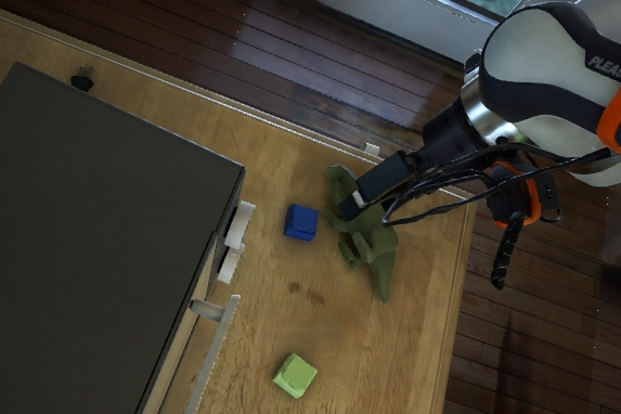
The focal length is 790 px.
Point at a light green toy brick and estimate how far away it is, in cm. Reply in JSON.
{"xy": [300, 379], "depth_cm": 80.4}
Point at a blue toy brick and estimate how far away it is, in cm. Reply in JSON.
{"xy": [296, 223], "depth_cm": 86.2}
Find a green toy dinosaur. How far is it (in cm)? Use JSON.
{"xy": [372, 251], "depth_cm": 85.7}
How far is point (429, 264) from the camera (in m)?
0.92
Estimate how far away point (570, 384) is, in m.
2.00
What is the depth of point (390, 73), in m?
2.17
